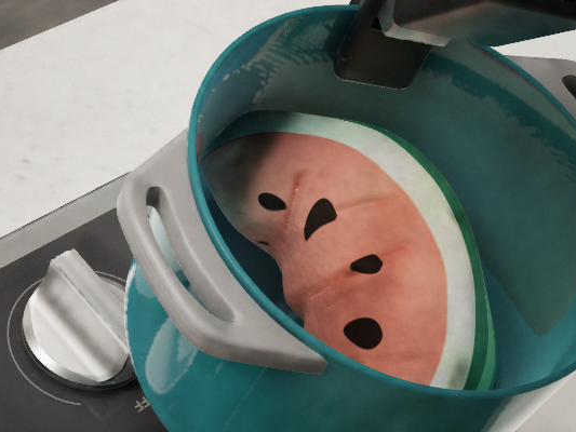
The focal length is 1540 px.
From the watermelon slice toy near <359, 202> to the stove knob near <77, 321> it is 111 mm.
From the camera's viewpoint, the farther of the stove knob near <77, 321> and the watermelon slice toy near <359, 202> is the stove knob.
From the lens, the point at <324, 381> is about 336 mm away.
The distance between the lens and the point at <279, 386> is 345 mm.
The distance from the camera to the point at <225, 274> is 334 mm.
